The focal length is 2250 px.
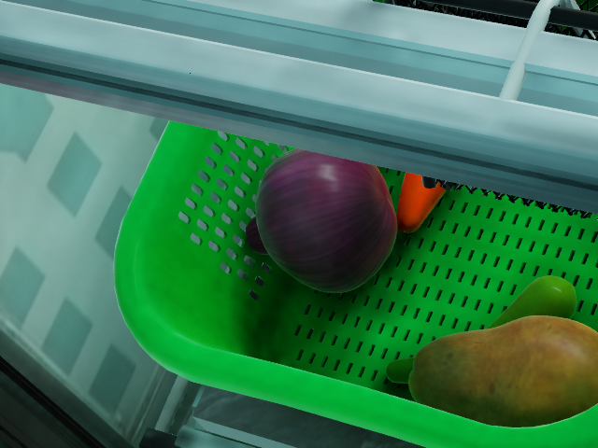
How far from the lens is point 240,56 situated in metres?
0.55

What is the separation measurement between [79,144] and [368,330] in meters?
0.15

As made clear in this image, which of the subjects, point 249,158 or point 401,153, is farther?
point 249,158

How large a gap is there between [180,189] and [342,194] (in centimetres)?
7.1

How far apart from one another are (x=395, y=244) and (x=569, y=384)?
0.494 ft

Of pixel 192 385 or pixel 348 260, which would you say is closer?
pixel 348 260

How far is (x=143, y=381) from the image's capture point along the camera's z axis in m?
1.10

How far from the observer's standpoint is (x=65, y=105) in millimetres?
997

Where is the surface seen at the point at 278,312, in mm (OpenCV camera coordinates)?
(-9, 41, 1035)

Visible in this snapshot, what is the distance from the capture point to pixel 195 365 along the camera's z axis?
0.92 metres

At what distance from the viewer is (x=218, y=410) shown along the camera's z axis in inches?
40.44

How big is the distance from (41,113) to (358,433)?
19.8 centimetres

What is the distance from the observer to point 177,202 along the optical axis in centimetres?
98.4

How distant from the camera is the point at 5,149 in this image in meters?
0.97

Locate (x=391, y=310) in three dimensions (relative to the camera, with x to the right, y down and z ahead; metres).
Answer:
(0.042, 0.039, 1.018)

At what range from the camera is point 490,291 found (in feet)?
3.28

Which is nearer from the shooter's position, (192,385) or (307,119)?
(307,119)
